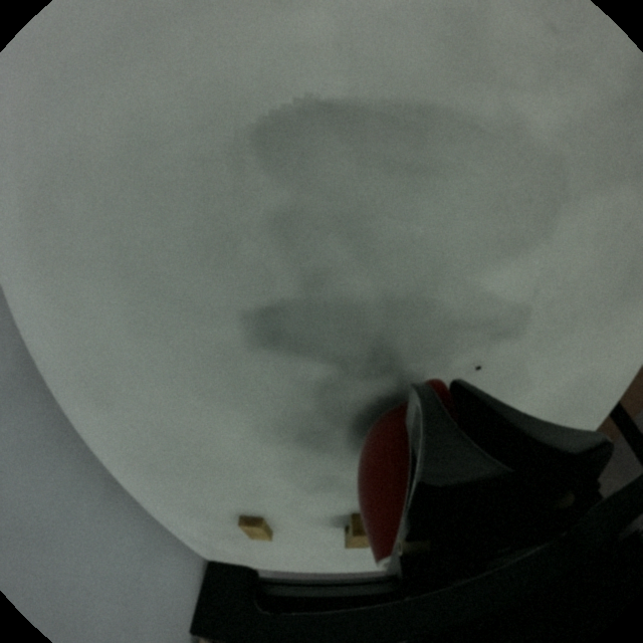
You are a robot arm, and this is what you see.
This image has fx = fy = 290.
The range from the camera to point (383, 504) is 11.3 centimetres.
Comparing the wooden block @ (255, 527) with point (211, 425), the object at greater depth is the wooden block @ (255, 527).
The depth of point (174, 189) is 10.0 centimetres.
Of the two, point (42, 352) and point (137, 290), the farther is point (42, 352).
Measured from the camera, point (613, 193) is 8.9 centimetres away.
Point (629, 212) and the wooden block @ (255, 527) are 42.6 centimetres apart.
